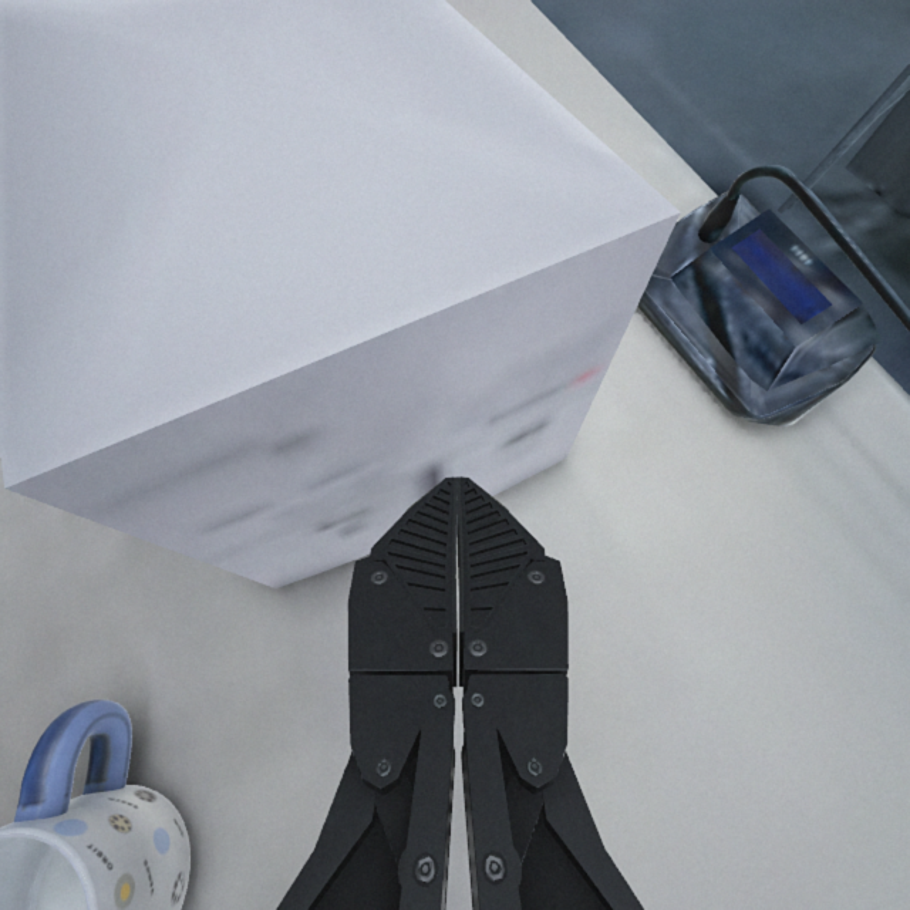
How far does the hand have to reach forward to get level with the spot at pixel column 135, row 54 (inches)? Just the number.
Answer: 5.2
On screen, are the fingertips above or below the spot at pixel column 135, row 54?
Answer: Below.
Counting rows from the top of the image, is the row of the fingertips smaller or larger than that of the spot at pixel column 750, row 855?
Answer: Smaller.
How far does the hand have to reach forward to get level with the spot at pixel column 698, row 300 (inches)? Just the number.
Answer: 11.1
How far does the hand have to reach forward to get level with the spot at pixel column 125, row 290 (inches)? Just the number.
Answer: 0.6
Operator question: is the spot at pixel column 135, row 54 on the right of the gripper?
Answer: No.
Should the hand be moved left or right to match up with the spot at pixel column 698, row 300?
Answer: right
